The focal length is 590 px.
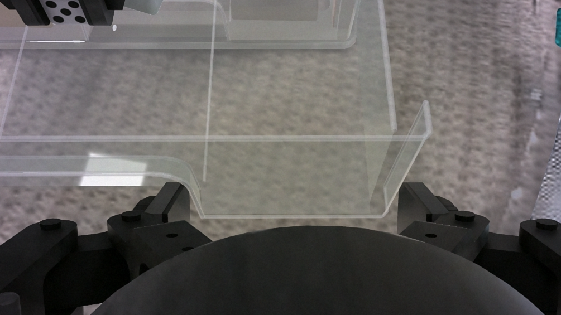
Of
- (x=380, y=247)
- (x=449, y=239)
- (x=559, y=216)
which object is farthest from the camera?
(x=559, y=216)

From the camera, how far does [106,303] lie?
6.6 centimetres

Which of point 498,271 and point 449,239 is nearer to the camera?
point 449,239

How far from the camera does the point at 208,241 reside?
0.390 ft

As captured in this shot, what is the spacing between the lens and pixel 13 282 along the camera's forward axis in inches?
4.44

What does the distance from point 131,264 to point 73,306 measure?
25 millimetres

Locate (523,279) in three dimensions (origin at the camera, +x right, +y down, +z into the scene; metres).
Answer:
(0.058, 0.029, 0.141)

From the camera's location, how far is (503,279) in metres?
0.14

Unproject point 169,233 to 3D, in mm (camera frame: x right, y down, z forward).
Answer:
(-23, 16, 124)

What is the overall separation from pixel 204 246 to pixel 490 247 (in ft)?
0.32

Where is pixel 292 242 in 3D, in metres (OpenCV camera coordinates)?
(0.001, 0.009, 0.061)

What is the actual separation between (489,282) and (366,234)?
14mm

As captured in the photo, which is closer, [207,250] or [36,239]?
[207,250]

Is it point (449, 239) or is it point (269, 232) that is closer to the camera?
point (269, 232)

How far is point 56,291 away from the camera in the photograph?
0.14m

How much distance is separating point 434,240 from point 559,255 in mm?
29

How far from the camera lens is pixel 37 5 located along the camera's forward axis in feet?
0.64

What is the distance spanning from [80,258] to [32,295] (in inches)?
0.81

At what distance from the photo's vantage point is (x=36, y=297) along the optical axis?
12.3cm

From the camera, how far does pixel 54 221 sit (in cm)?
14.3

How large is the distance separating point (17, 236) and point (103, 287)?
23 mm

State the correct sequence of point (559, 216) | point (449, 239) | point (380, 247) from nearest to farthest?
1. point (380, 247)
2. point (449, 239)
3. point (559, 216)

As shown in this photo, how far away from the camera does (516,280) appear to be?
0.465 feet
